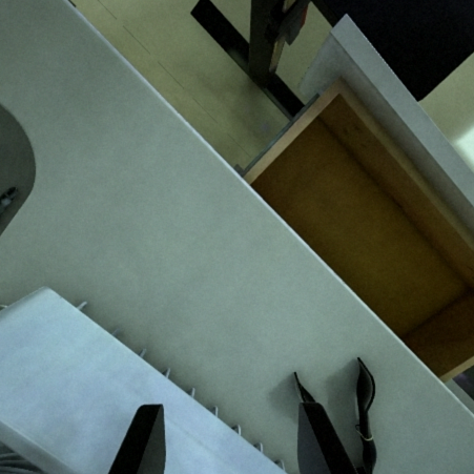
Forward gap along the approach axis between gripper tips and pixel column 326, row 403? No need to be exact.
Around 19 cm forward.
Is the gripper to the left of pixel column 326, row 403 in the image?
Yes.
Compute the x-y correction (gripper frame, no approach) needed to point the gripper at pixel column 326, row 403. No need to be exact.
Move the gripper 11 cm right and 14 cm down.
